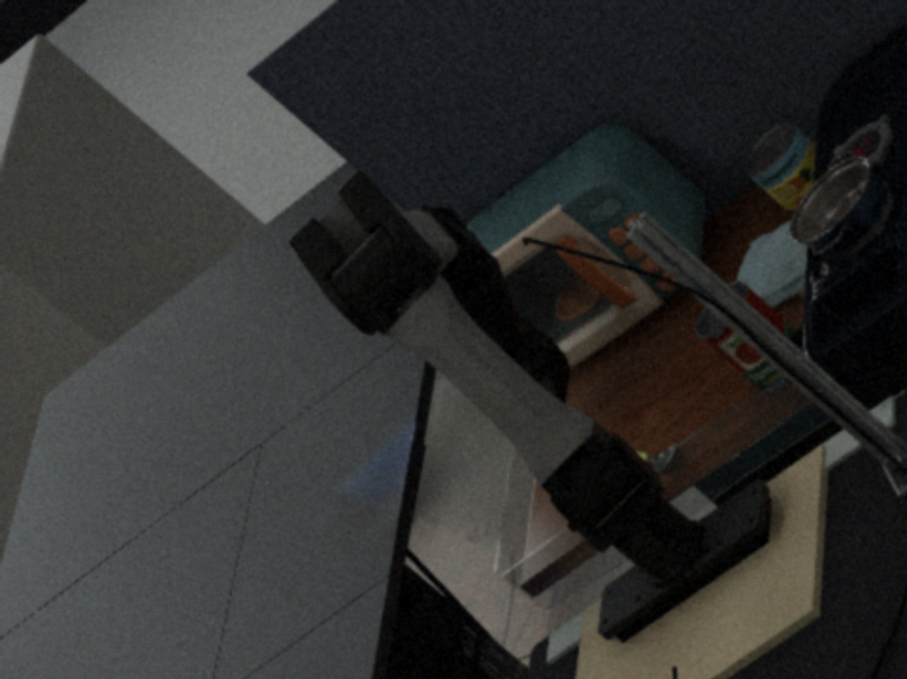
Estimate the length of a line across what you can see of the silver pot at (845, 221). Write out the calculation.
True size ≈ 9.0 cm
Edge pixels: (808, 245), (873, 169)
Apparent size = √((873 - 808)² + (245 - 169)²) = 100 px
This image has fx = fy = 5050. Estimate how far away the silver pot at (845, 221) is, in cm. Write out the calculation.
Distance from the camera = focal length · true size / apparent size = 5050 · 9.0 / 100 = 454.5 cm
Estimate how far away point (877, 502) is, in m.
4.406
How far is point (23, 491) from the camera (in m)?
5.787
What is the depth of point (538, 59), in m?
4.917
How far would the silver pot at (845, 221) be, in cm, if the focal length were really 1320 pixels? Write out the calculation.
Distance from the camera = focal length · true size / apparent size = 1320 · 9.0 / 100 = 118.8 cm
